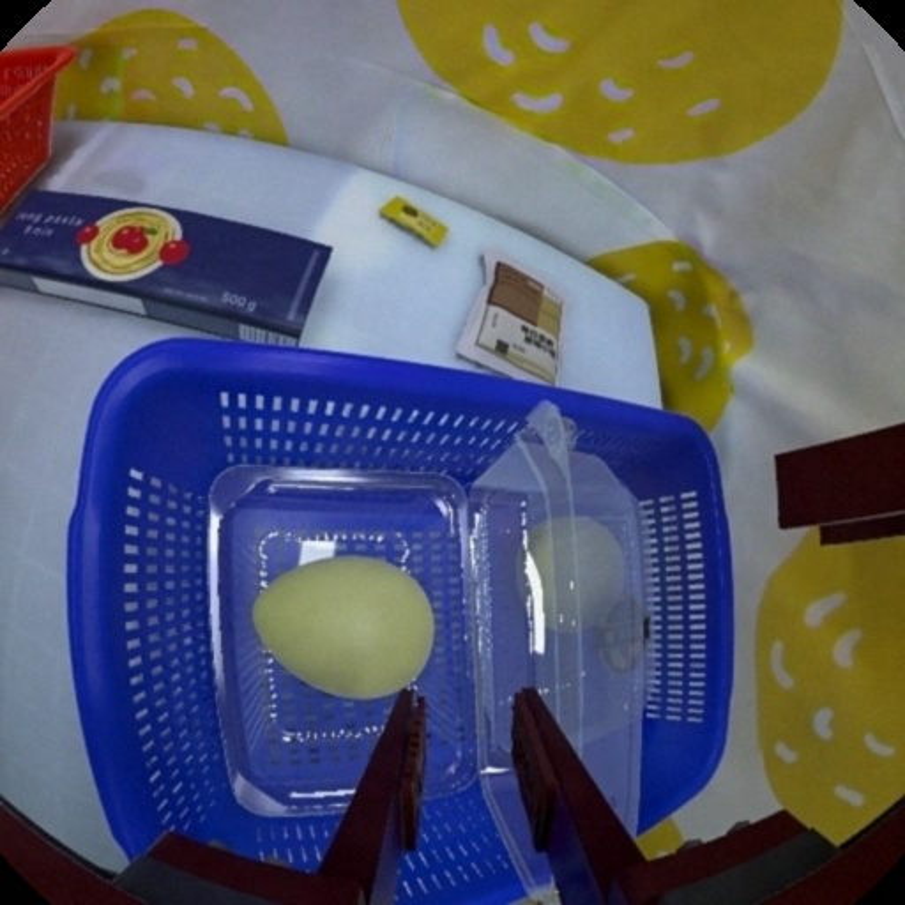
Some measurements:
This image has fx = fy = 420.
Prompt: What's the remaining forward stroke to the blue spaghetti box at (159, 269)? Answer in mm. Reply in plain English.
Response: In the pointing direction, the distance still to close between the jaws and the blue spaghetti box at (159, 269) is 73 millimetres.

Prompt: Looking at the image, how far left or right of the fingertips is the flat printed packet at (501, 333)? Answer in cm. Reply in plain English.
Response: Measured sideways from the fingers, the position of the flat printed packet at (501, 333) is 3.4 centimetres right.

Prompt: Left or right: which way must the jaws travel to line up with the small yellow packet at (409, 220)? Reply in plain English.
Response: The small yellow packet at (409, 220) is positioned to the gripper's left.

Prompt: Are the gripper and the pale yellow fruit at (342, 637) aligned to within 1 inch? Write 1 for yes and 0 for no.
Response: 0

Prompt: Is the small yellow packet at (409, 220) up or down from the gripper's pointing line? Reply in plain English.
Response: To aim directly at the small yellow packet at (409, 220), the end effector must shift, in its own frame, up.

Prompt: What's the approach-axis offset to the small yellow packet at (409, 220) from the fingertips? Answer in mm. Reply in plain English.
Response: The along-axis distance from the fingertips to the small yellow packet at (409, 220) works out to 180 millimetres.

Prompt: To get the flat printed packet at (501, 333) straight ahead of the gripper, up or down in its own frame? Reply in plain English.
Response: For pointing at the flat printed packet at (501, 333), the required vertical shift in the end effector's frame is up.

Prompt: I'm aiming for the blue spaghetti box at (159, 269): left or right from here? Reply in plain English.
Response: In the photo, the blue spaghetti box at (159, 269) is found to the left of the gripper.

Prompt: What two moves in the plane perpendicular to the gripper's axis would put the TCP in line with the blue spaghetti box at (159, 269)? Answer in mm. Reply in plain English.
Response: Aligning the claw with the blue spaghetti box at (159, 269) in the tool frame takes 185 millimetres left and 198 millimetres up.

